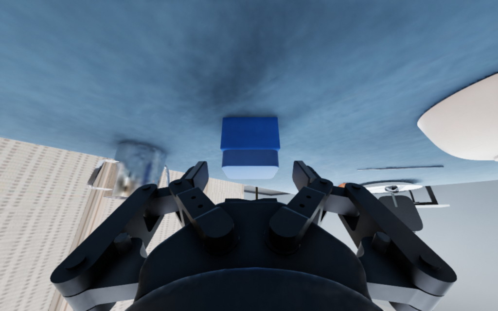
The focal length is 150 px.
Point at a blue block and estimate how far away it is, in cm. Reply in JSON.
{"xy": [247, 142], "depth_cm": 15.6}
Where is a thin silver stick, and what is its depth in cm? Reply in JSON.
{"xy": [369, 169], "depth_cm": 35.9}
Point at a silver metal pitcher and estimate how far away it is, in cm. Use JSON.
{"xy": [131, 157], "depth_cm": 21.8}
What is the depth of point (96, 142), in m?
0.23
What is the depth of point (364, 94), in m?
0.14
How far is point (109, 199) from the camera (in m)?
0.72
